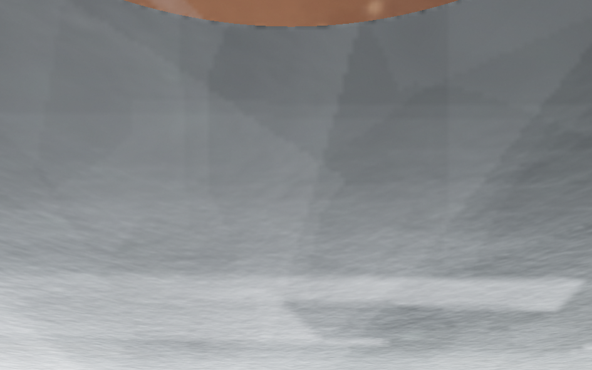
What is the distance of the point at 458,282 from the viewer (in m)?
0.037

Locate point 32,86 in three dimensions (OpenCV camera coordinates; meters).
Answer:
(-0.009, -0.004, 0.020)

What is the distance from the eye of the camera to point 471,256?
0.033 m

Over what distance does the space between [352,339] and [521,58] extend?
0.036 m

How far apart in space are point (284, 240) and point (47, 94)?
0.60 inches

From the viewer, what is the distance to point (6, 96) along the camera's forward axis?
2.0 centimetres

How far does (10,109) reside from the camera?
0.068 feet

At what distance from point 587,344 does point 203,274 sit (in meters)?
0.038

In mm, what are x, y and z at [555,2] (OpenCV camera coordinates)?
(8, -5, 17)

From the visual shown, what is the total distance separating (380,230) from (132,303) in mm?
21

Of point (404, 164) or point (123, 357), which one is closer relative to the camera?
point (404, 164)

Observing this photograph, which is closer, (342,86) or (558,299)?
(342,86)

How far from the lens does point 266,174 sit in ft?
0.082

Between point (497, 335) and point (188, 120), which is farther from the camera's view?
point (497, 335)

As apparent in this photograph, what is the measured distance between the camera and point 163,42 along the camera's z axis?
0.018 metres

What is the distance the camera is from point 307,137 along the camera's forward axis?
0.074 ft

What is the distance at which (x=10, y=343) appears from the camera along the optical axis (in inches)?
1.96

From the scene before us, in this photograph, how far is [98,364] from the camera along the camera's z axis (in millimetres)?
57

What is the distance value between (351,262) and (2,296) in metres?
0.025

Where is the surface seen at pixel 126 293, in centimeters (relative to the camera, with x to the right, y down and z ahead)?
(-1.2, 0.8, 3.9)

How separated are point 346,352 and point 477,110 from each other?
1.48 inches
